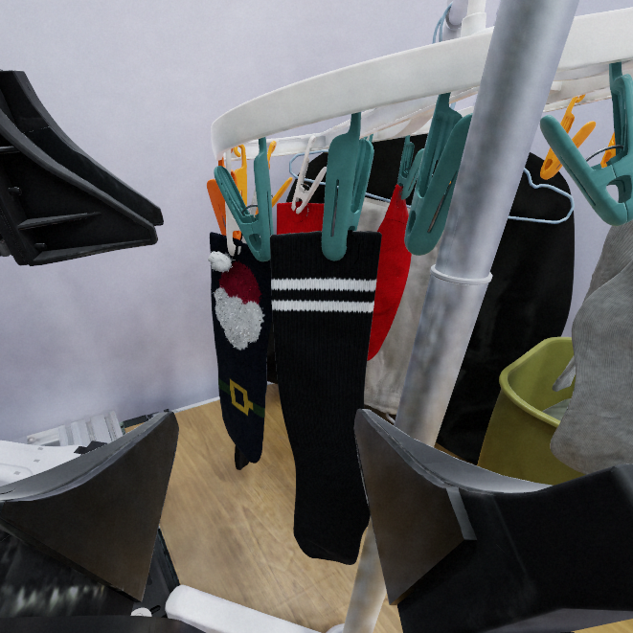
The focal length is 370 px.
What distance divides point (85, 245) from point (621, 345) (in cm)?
39.1

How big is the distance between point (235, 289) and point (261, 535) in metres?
0.32

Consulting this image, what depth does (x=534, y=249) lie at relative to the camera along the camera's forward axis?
628mm

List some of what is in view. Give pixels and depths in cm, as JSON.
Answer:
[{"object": "black sock", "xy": [334, 337], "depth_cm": 24.5}, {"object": "metal clothes rack", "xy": [543, 6], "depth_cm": 12.0}, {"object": "white oval clip hanger", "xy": [396, 98], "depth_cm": 18.1}]

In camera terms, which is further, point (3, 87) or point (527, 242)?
point (527, 242)

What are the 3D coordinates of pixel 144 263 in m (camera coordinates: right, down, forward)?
(-0.270, -0.071, 0.577)

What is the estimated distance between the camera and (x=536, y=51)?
0.404ft

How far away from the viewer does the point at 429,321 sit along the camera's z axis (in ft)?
0.52

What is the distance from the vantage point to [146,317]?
0.60 m

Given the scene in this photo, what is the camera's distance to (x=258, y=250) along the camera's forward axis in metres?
0.25

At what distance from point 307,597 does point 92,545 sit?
38.8 cm

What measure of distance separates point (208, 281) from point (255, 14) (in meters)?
0.35

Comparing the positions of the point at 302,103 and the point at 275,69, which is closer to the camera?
the point at 302,103

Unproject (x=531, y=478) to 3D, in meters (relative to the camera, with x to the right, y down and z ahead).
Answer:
(0.269, 0.212, 0.463)

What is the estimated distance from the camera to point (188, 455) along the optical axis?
0.54 meters

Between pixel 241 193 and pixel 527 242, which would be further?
pixel 527 242

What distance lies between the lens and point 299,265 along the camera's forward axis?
0.23 meters

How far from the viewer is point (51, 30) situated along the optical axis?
45.0 cm
